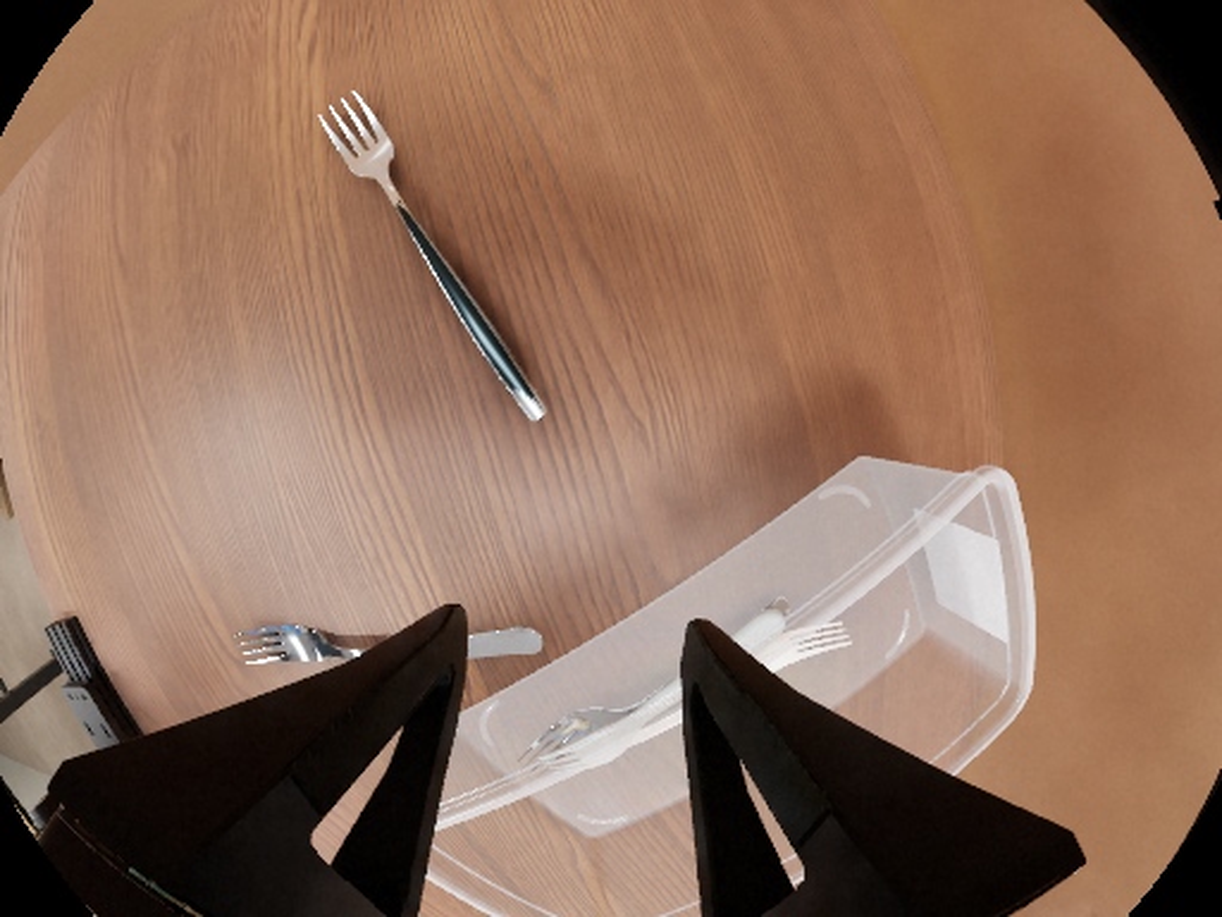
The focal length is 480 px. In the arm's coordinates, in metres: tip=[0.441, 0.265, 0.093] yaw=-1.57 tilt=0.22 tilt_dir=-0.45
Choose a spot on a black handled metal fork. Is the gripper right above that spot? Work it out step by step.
Black handled metal fork: pixel (485, 335)
Where the gripper would land: (563, 485)
Offset right in the image ≈ -0.038 m
Offset up in the image ≈ 0.068 m
Image right, in the arm's axes = (cos(yaw), sin(yaw)) = (cos(-1.57), sin(-1.57)) = (0.001, -1.000)
Image up, in the arm's axes = (-sin(yaw), cos(yaw)) = (1.000, 0.001)
Move = offset right × image right + offset up × image up = -0.038 × (0.001, -1.000) + 0.068 × (1.000, 0.001) = (0.068, 0.038) m
Goal = tip + move = (0.441, 0.265) + (0.068, 0.038) = (0.509, 0.303) m
Length of the move = √(0.068² + 0.038²) = 0.078 m
Lined up (within 0.02 m)? 0.078 ≥ 0.02, so no
